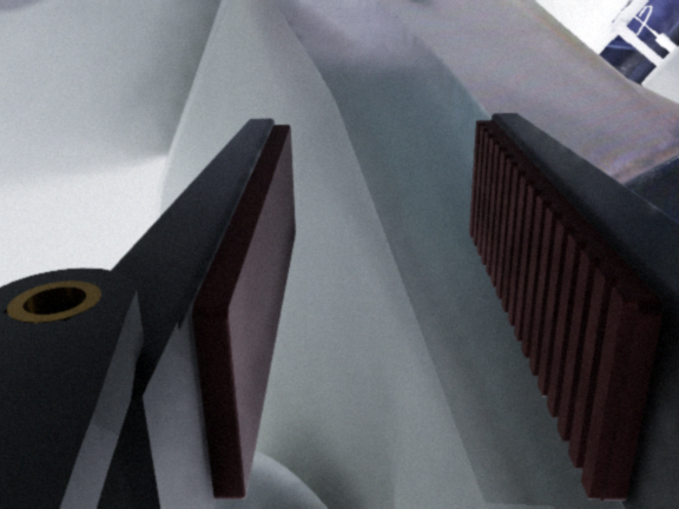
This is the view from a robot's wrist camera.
**Which is nearest the camera out of point x=399, y=481 and point x=292, y=343?
A) point x=292, y=343 B) point x=399, y=481**
B

**Point x=555, y=368 vs point x=68, y=281: how much deeper into the scene is the first?
A) 0.03 m B) 0.01 m**
A

**Need depth of point x=462, y=129 from the camera.
A) 0.12 m B) 0.19 m C) 0.08 m**
B

**Please determine how far apart point x=588, y=329 and point x=399, y=481 are.
A) 0.11 m B) 0.01 m C) 0.05 m D) 0.03 m**
A

